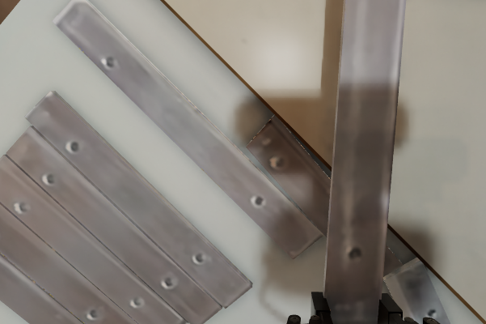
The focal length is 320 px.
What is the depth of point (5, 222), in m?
0.239
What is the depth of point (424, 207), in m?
0.230
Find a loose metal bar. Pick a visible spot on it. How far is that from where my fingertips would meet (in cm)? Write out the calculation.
Where the fingertips would meet: at (350, 310), depth ≈ 17.5 cm
Loose metal bar: at (365, 216), depth ≈ 16.2 cm
Ahead = object depth - fingertip depth = 16.2 - 17.5 = -1.3 cm
Right of the fingertips ≈ 0.5 cm
Down from the fingertips ≈ -5.5 cm
Total distance = √(ahead² + right² + down²) = √((-1.3)² + 0.5² + (-5.5)²) = 5.7 cm
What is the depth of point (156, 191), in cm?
23.7
